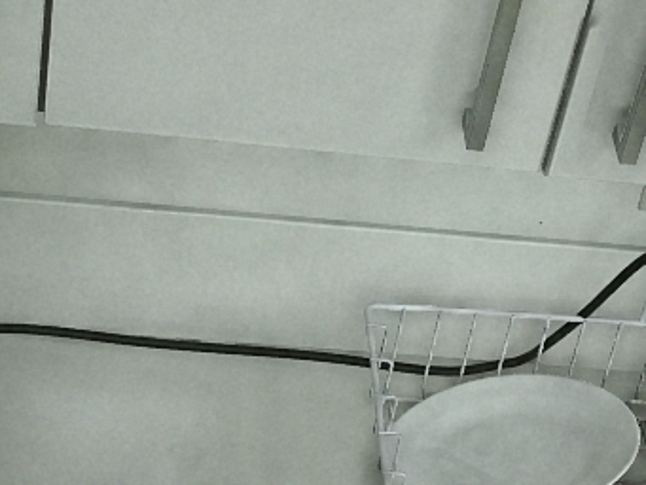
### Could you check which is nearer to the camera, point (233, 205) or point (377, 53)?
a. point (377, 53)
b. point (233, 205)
a

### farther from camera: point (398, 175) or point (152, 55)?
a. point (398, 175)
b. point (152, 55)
a

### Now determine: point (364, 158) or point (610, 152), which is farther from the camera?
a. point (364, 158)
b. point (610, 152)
a

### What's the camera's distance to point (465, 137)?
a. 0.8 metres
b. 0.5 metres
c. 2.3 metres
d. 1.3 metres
d

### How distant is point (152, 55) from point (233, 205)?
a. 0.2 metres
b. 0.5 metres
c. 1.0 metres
b

